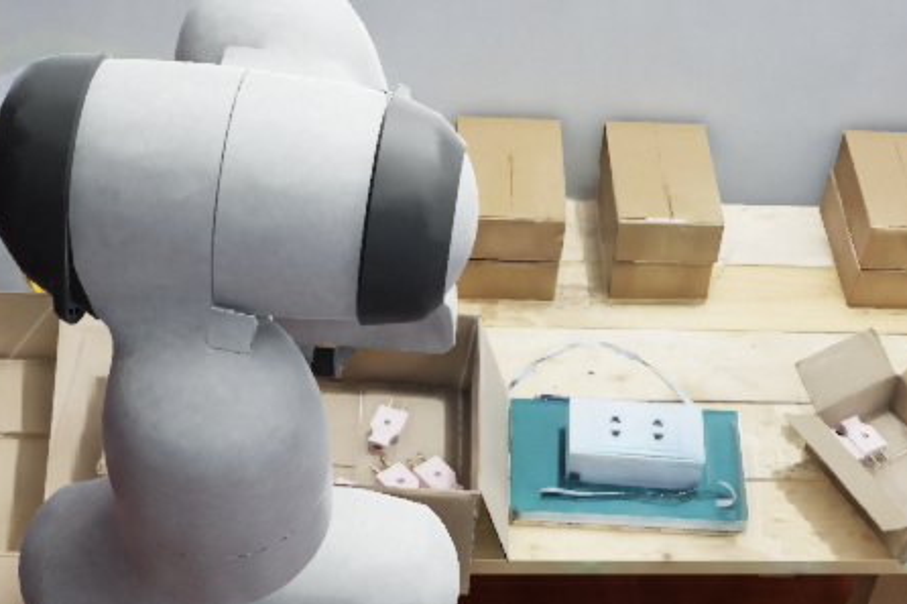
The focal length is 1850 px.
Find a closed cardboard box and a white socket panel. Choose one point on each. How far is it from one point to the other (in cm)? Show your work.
Closed cardboard box: pixel (676, 186), depth ≈ 176.4 cm
White socket panel: pixel (602, 432), depth ≈ 161.5 cm
Offset across the image ≈ 24.6 cm
Depth offset = 176.4 - 161.5 = 14.9 cm
Distance = √(offset across the image² + depth offset²) = √(24.6² + 14.9²) = 28.8 cm
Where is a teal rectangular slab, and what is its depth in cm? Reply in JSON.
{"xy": [535, 415], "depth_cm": 167.2}
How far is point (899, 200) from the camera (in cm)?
178.4
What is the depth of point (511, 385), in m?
1.711
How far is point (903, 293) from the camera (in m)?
1.821
